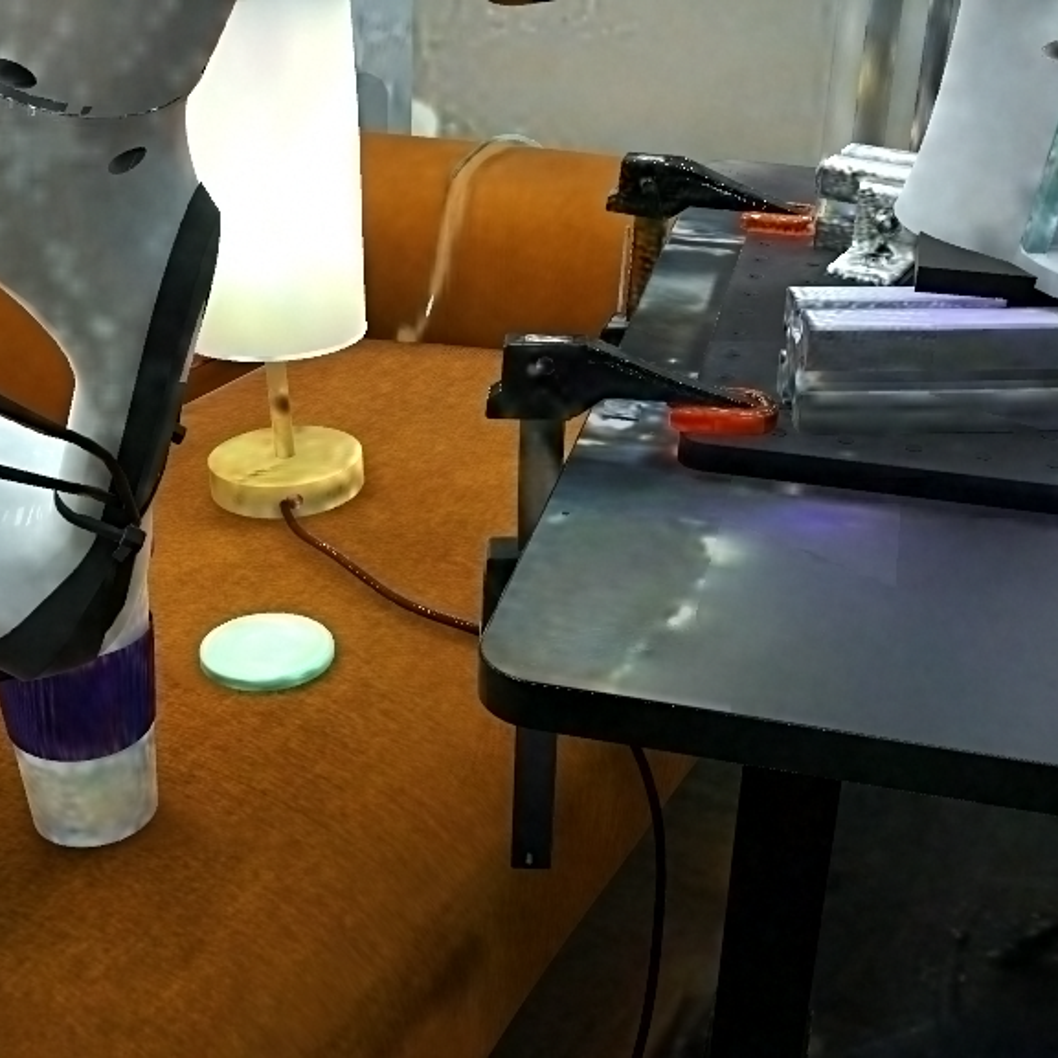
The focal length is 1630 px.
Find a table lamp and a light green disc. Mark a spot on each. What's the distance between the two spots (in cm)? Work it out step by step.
Table lamp: at (265, 454), depth ≈ 125.8 cm
Light green disc: at (254, 651), depth ≈ 103.0 cm
Offset across the image ≈ 13.7 cm
Depth offset = 125.8 - 103.0 = 22.8 cm
Total distance = sqrt(offset across the image^2 + depth offset^2) = sqrt(13.7^2 + 22.8^2) = 26.6 cm
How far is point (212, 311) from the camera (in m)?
1.140
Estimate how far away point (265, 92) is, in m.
1.072
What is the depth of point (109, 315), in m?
0.546
